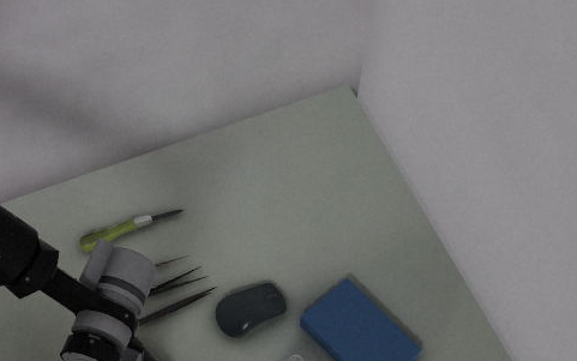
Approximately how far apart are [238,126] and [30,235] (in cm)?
71.2

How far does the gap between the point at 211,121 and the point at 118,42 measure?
0.279 metres

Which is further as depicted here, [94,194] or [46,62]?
[94,194]

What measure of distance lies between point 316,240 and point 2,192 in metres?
0.432

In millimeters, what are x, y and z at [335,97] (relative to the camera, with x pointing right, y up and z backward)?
(69, 122, -1858)

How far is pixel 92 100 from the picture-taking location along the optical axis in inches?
64.14

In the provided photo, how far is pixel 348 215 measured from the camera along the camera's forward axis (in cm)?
175.5

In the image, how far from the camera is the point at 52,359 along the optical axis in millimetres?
1624

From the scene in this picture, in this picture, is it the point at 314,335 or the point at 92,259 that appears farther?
the point at 314,335

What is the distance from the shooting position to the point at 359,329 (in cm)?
163.3

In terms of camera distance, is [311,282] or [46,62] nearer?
[46,62]

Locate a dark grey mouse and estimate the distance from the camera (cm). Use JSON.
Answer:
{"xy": [253, 314], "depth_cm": 163.7}

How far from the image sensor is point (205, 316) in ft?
5.463

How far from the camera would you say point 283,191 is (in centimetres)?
177.0

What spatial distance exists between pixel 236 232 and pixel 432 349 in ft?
1.024

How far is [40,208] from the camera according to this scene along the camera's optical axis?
1.739 m

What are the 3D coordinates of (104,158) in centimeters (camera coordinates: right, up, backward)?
(-25.6, 3.0, -175.9)

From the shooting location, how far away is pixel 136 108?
1.687m
